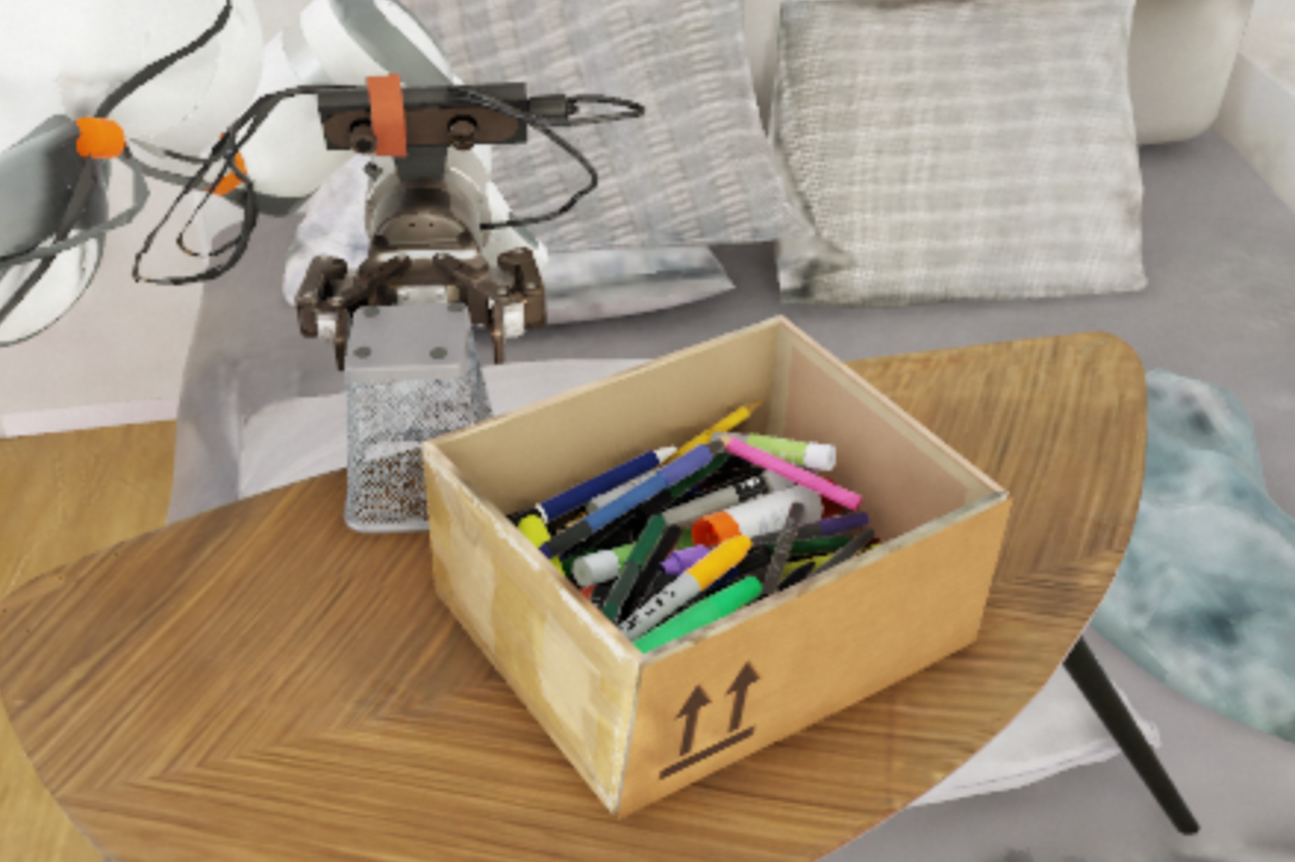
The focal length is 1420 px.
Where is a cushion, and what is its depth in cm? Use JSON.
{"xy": [902, 98], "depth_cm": 195.7}
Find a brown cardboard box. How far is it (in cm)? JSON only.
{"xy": [846, 610], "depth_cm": 68.5}
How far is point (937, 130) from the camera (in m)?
1.951
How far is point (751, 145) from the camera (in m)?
1.892
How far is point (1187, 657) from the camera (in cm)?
141.3
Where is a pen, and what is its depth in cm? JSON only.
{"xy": [616, 595], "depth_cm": 72.2}
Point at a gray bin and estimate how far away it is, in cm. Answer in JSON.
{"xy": [378, 336], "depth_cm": 82.8}
